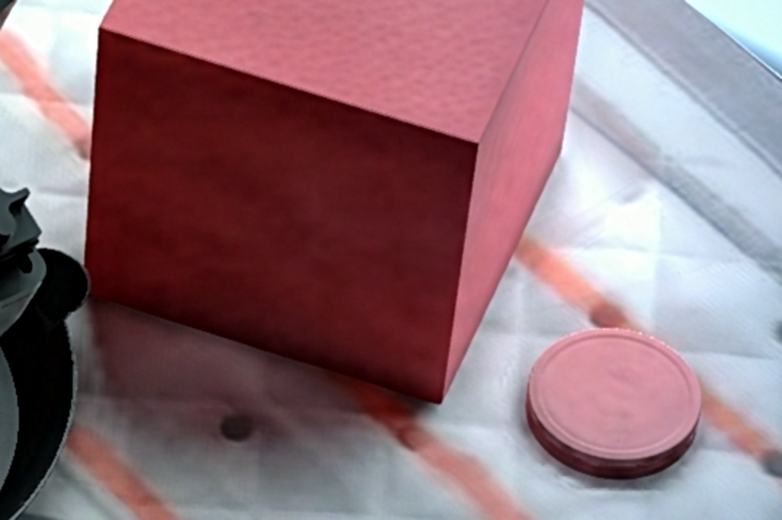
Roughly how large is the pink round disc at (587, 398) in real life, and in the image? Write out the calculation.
Physical size ≈ 4.5 cm
Endpoints: (527, 386), (698, 421)
Size in pixels = √((698 - 527)² + (421 - 386)²) = 175 px
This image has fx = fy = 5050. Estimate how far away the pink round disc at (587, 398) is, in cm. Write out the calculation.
Depth = focal length · physical size / size in pixels = 5050 · 4.5 / 175 = 129.9 cm
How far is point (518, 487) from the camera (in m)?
1.29
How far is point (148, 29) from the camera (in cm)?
125.2
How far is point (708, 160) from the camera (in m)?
1.36
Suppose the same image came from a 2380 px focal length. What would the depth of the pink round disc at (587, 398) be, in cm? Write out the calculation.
Depth = focal length · physical size / size in pixels = 2380 · 4.5 / 175 = 61.2 cm
